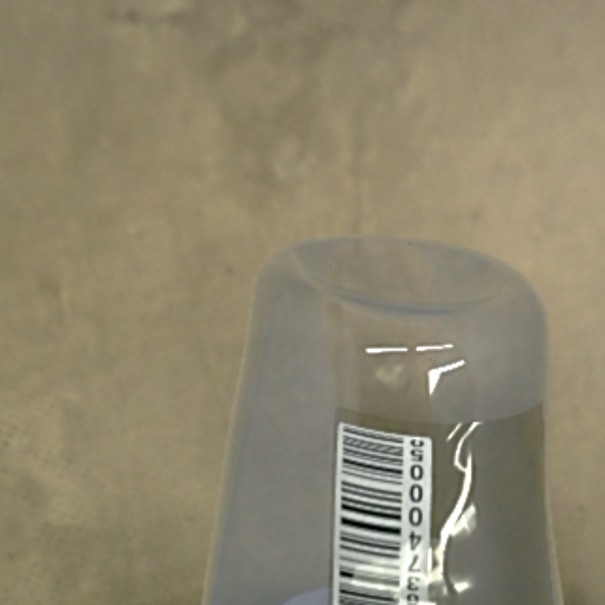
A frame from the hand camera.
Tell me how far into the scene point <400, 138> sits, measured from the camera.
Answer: Approx. 13.5 cm.
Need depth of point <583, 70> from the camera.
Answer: Approx. 13.2 cm.
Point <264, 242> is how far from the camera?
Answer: Approx. 14.0 cm.
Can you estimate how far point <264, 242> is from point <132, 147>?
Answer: Approx. 2.8 cm.
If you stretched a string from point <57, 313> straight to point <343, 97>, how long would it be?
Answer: Approx. 6.4 cm.
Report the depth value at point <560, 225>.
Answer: Approx. 13.9 cm.
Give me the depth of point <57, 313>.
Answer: Approx. 14.4 cm.
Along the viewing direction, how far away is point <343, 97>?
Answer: Approx. 13.3 cm.
